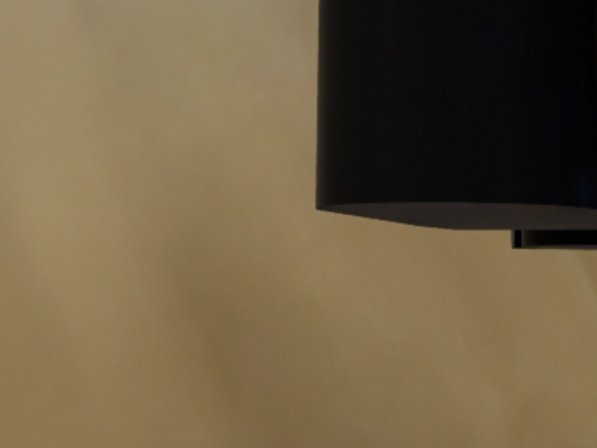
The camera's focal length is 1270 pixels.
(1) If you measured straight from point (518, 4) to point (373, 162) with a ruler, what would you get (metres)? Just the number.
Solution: 0.008
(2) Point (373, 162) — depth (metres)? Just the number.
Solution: 0.047
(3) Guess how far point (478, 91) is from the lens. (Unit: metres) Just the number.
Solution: 0.046
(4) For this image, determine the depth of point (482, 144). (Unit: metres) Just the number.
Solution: 0.046
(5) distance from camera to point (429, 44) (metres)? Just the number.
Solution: 0.047
